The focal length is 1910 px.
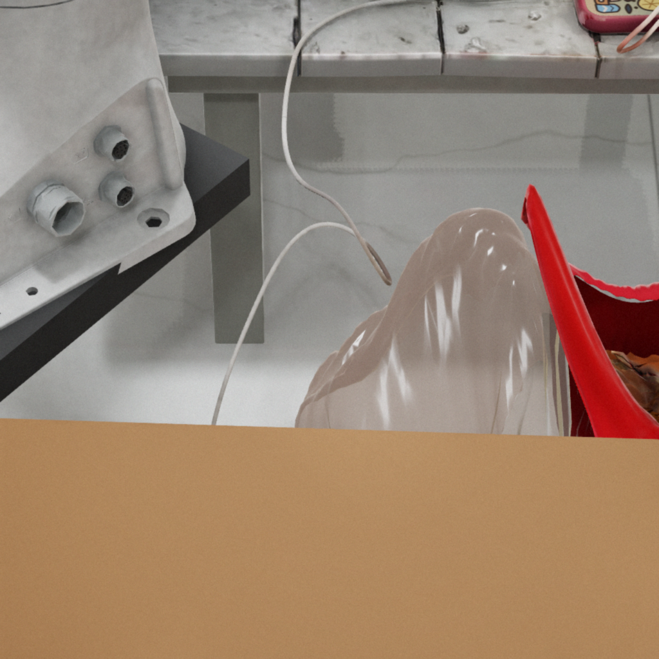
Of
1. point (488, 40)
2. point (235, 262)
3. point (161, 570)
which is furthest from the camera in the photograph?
point (235, 262)

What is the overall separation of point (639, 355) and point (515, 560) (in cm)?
42.6

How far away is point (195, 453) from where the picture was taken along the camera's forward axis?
2.830ft

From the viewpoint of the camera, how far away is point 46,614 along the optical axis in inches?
31.47

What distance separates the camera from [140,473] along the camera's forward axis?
854mm

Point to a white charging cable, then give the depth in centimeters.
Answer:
(365, 246), 111.8 centimeters

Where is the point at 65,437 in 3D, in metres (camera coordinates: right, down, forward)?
(-0.120, 0.049, 0.868)

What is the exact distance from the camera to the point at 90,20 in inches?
35.85

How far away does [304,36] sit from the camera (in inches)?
44.63

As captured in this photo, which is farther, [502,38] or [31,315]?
[502,38]

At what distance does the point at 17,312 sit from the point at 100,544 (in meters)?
0.161

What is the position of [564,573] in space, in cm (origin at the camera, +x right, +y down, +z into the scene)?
(10.1, 10.5, 81.7)

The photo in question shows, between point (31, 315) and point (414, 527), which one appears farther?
point (31, 315)

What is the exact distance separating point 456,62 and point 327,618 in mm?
445

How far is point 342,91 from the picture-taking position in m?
1.192

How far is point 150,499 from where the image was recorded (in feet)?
2.768

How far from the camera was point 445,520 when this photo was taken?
0.837 meters

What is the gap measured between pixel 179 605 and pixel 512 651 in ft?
0.462
